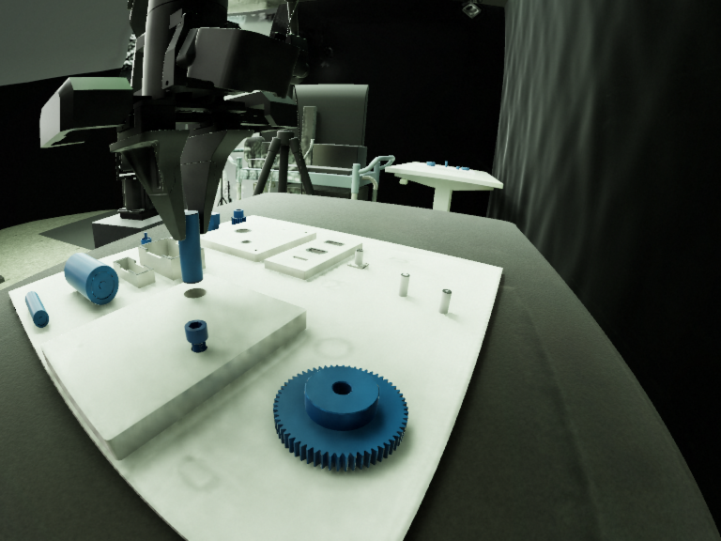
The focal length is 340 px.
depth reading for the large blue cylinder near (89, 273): 207mm
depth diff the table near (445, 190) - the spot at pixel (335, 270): 1385mm
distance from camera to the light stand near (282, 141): 963mm
